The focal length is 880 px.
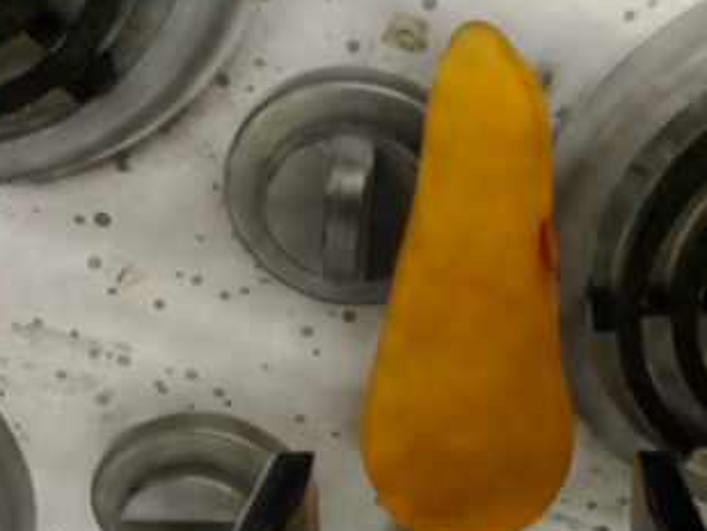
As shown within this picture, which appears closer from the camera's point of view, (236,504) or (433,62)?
(433,62)

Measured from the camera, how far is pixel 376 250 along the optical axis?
0.18 m

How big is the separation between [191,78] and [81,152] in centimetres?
2.7

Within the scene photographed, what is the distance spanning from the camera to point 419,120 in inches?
6.80

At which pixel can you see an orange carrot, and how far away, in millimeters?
(465,305), 158 millimeters

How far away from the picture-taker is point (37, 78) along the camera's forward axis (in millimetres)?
164

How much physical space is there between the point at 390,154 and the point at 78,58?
58 millimetres

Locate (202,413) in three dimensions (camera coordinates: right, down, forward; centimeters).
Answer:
(-3.5, 3.4, 22.3)

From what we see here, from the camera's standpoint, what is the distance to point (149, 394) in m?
0.22

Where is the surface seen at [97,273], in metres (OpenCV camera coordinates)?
(-0.055, 0.001, 0.206)

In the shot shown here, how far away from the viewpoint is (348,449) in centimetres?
22.4

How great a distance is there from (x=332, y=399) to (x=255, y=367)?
20 mm

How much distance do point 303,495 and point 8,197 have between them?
0.325 feet

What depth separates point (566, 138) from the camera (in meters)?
0.17

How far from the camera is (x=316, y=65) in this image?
17.5 cm

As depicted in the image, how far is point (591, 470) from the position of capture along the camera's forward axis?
22.0 centimetres
